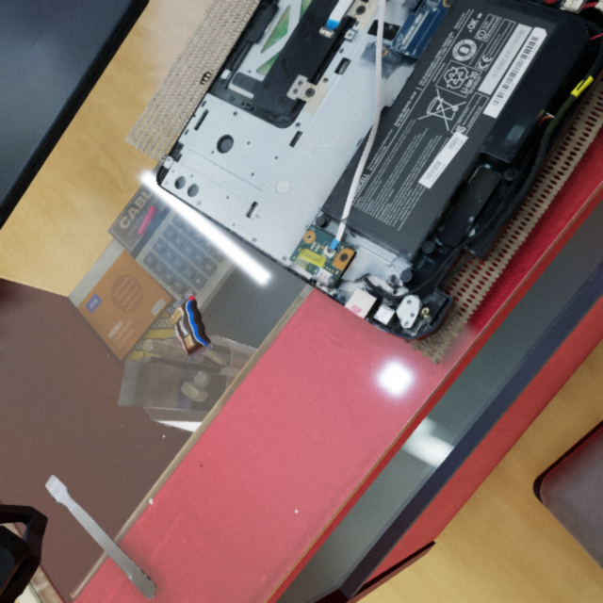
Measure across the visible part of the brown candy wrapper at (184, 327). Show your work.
Real size ≈ 2.0 cm
Edge pixels: (175, 332), (201, 319)
Apparent size = √((201 - 175)² + (332 - 319)²) = 29 px
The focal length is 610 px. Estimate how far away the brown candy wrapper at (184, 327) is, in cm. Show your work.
Depth = focal length × real size / apparent size = 610 × 2.0 / 29 = 42.1 cm
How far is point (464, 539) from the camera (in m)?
1.131
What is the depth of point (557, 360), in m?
0.780
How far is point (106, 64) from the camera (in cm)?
48.6
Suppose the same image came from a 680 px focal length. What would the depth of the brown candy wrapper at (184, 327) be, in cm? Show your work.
Depth = focal length × real size / apparent size = 680 × 2.0 / 29 = 46.9 cm
